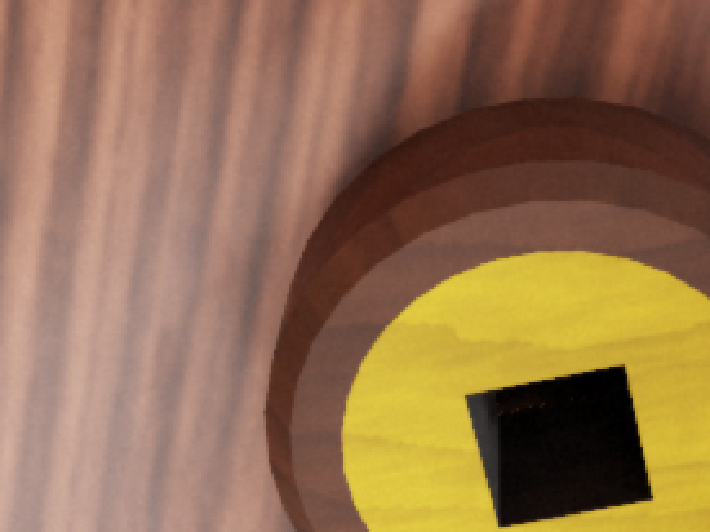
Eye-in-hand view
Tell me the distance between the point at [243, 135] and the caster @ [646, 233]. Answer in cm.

Around 4.1 centimetres.

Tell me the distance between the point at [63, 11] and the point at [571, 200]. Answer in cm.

Around 5.0 centimetres.

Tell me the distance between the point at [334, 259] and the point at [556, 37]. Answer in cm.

Around 3.0 centimetres.

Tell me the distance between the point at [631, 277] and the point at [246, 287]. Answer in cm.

Around 4.2 centimetres.

